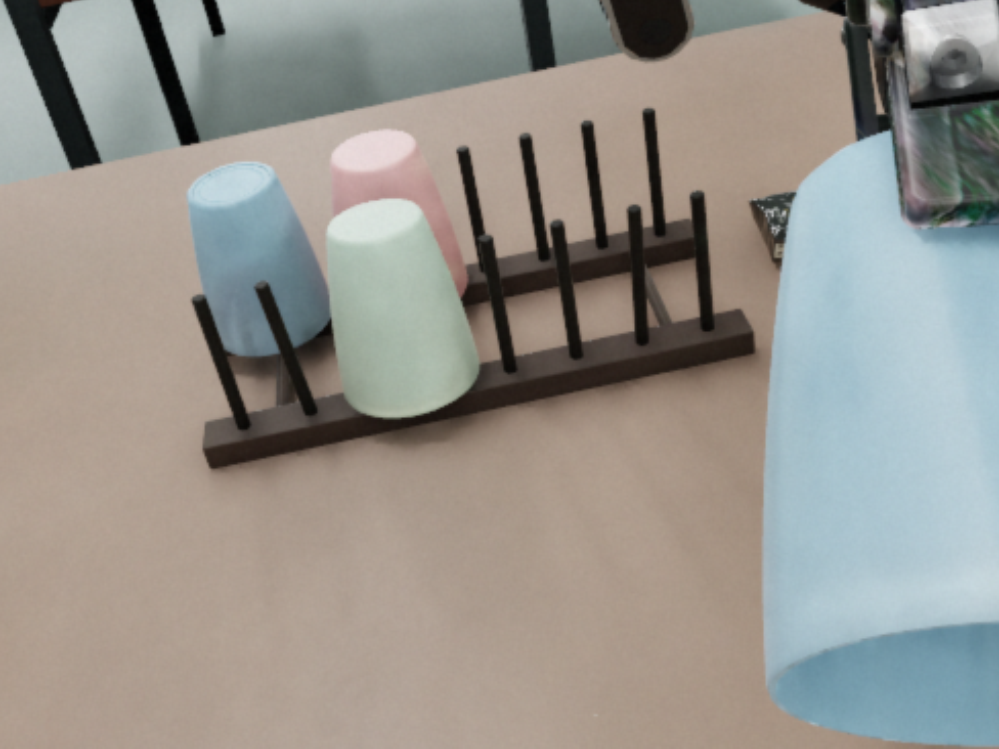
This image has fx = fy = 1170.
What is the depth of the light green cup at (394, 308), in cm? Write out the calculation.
Physical span ~ 12.0 cm
Endpoints: (368, 202), (420, 412)
Apparent span = sqrt((420 - 368)**2 + (412 - 202)**2) = 216 px
Distance = focal length * physical span / apparent span = 1170 * 12.0 / 216 = 65.0 cm
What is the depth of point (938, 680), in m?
0.232
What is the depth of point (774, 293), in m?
0.730
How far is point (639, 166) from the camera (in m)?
0.890
